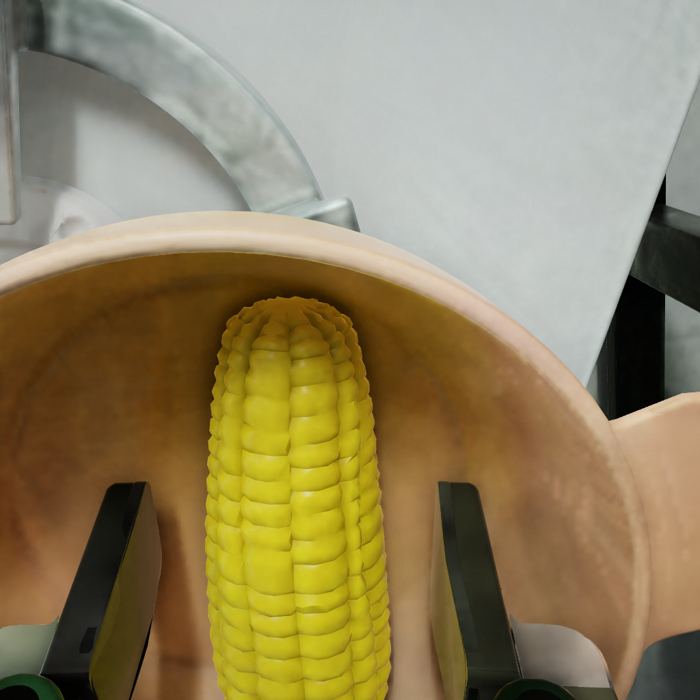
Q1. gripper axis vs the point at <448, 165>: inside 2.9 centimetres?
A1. nope

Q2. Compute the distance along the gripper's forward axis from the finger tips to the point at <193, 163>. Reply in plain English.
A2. It's 5.5 centimetres.

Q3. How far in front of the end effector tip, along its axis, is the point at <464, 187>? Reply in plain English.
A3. 5.8 centimetres more.

